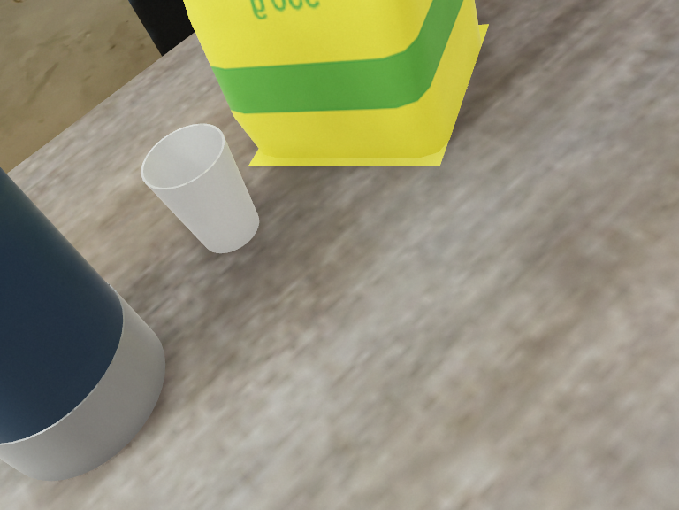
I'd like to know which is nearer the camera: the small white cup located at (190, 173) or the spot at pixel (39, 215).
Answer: It's the spot at pixel (39, 215).
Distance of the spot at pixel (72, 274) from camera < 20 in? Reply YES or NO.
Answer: YES
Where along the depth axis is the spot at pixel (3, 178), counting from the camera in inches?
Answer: Approximately 9.3 in.
